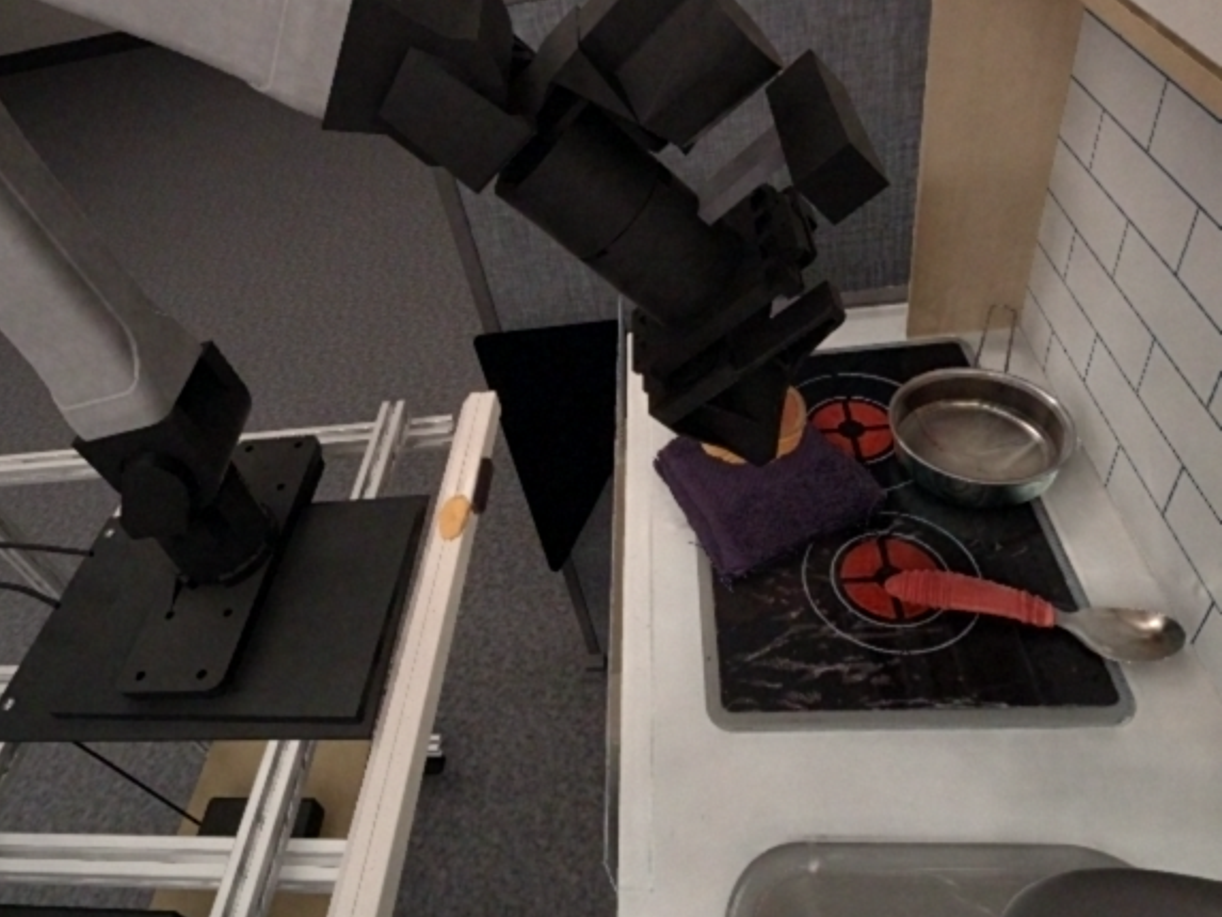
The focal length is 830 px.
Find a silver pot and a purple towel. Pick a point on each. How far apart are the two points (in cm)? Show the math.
Silver pot: at (977, 412), depth ≈ 53.1 cm
Purple towel: at (745, 540), depth ≈ 48.1 cm
Offset in the image plane ≈ 17.5 cm
Depth offset = 53.1 − 48.1 = 5.0 cm
Distance = √(offset in the image plane² + depth offset²) = √(17.5² + 5.0²) = 18.2 cm
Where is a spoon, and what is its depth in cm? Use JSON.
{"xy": [1124, 642], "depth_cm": 40.4}
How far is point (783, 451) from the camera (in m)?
0.439
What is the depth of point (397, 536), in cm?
54.5
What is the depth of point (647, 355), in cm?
39.7
